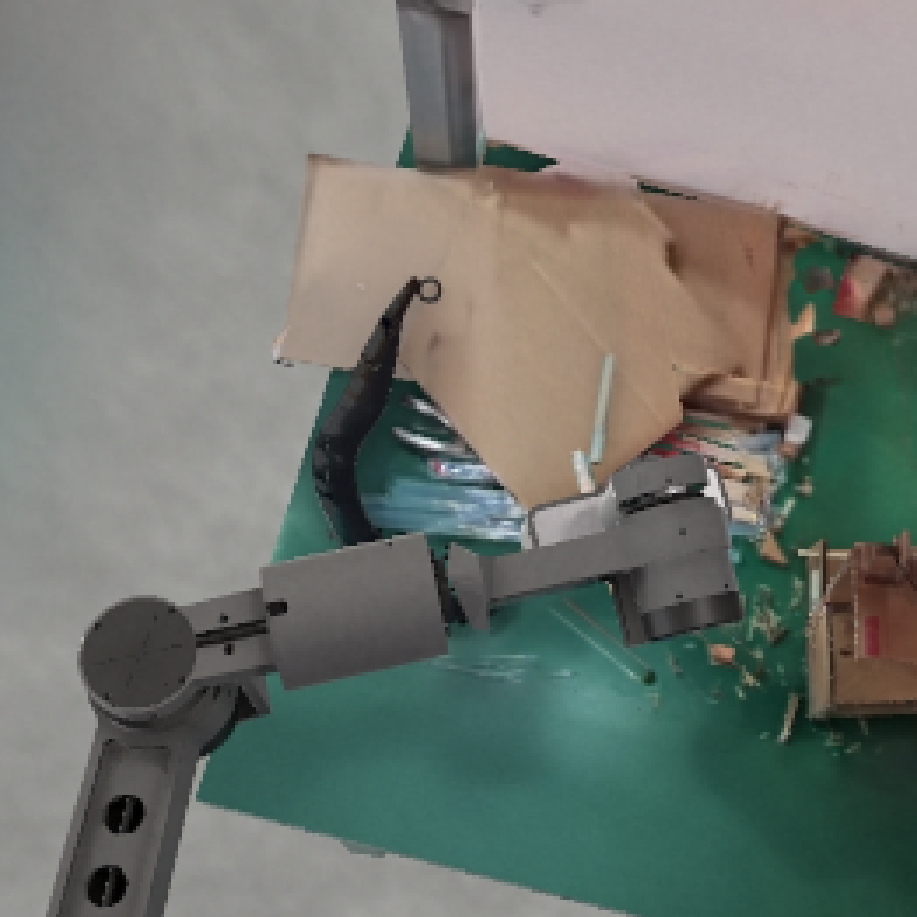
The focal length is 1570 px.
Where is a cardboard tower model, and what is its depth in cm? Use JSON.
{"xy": [911, 635], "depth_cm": 106.9}
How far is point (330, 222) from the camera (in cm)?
137.0
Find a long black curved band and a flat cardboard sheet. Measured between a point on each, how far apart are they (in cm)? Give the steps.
Long black curved band: pixel (348, 439), depth ≈ 127.3 cm
Flat cardboard sheet: pixel (540, 320), depth ≈ 135.4 cm
Gap across the image ≈ 18.0 cm
Depth gap = 135.4 - 127.3 = 8.1 cm
Total distance = √(gap across the image² + depth gap²) = √(18.0² + 8.1²) = 19.7 cm
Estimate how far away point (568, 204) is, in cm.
139.8
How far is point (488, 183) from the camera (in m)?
1.397
